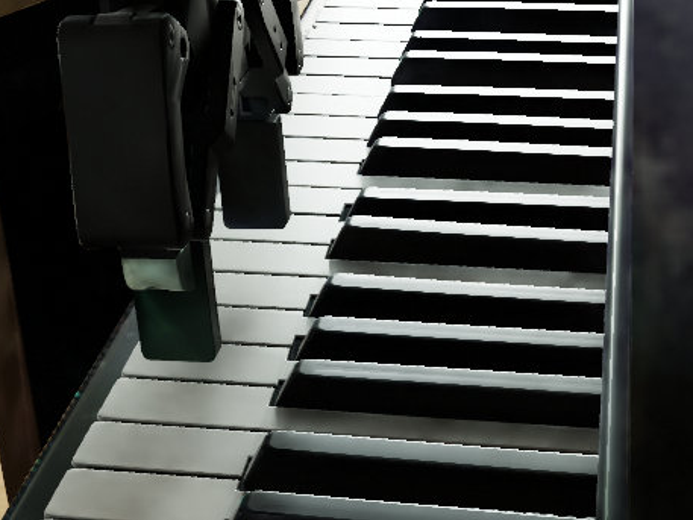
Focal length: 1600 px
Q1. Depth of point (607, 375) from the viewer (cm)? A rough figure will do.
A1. 43cm

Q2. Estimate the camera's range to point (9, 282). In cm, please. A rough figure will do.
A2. 100cm

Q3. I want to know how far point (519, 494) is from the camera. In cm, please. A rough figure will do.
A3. 41cm

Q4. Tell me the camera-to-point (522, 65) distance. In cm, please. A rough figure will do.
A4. 68cm

